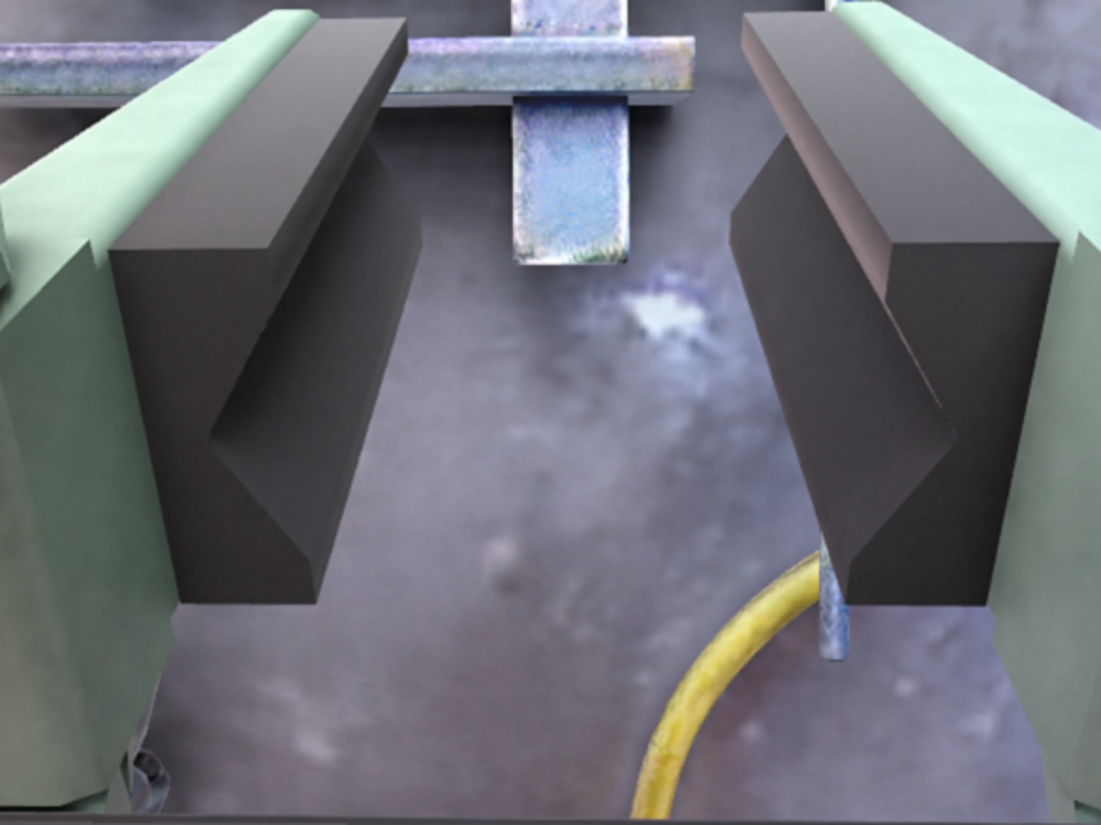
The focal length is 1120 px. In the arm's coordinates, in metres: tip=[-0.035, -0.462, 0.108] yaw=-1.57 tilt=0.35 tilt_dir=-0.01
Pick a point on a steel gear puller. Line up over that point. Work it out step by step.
Steel gear puller: pixel (557, 57)
Where the gripper would land: (573, 152)
Error right in the picture ≈ -0.002 m
Error up in the picture ≈ 0.012 m
Picture right, in the arm's axes = (cos(yaw), sin(yaw)) = (cos(-1.57), sin(-1.57)) = (0.001, -1.000)
Picture up, in the arm's axes = (-sin(yaw), cos(yaw)) = (1.000, 0.001)
Move = error right * picture right + error up * picture up = -0.002 * (0.001, -1.000) + 0.012 * (1.000, 0.001) = (0.012, 0.002) m
Goal = tip + move = (-0.035, -0.462) + (0.012, 0.002) = (-0.023, -0.460) m
Length of the move = sqrt(0.012^2 + 0.002^2) = 0.012 m
Lined up to begin with (within 0.02 m)? 0.012 < 0.02, so yes
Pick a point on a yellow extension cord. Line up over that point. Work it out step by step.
Yellow extension cord: pixel (763, 611)
Where the gripper would land: (573, 152)
Error right in the picture ≈ 0.028 m
Error up in the picture ≈ -0.069 m
Picture right, in the arm's axes = (cos(yaw), sin(yaw)) = (cos(-1.57), sin(-1.57)) = (0.001, -1.000)
Picture up, in the arm's axes = (-sin(yaw), cos(yaw)) = (1.000, 0.001)
Move = error right * picture right + error up * picture up = 0.028 * (0.001, -1.000) + (-0.069) * (1.000, 0.001) = (-0.069, -0.028) m
Goal = tip + move = (-0.035, -0.462) + (-0.069, -0.028) = (-0.104, -0.490) m
Length of the move = sqrt((-0.069)^2 + (-0.028)^2) = 0.074 m
Lined up to begin with (within 0.02 m)? 0.074 >= 0.02, so no
